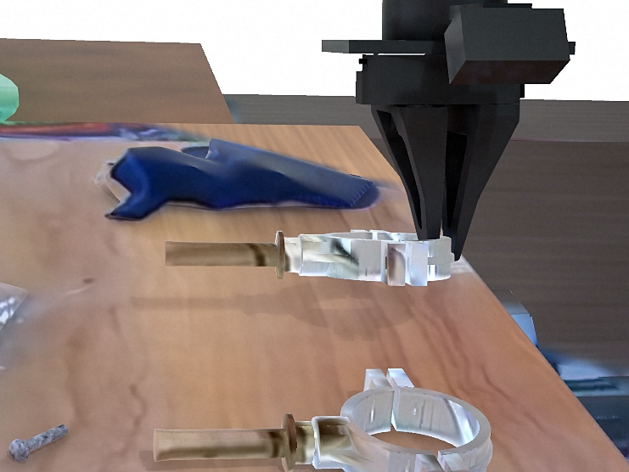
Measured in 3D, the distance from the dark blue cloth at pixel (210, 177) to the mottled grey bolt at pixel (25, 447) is 338mm.
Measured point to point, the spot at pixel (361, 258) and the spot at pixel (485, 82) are 104mm apart.
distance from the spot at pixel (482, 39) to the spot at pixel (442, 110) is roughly 72mm
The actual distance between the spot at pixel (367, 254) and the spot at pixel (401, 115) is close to 63mm.
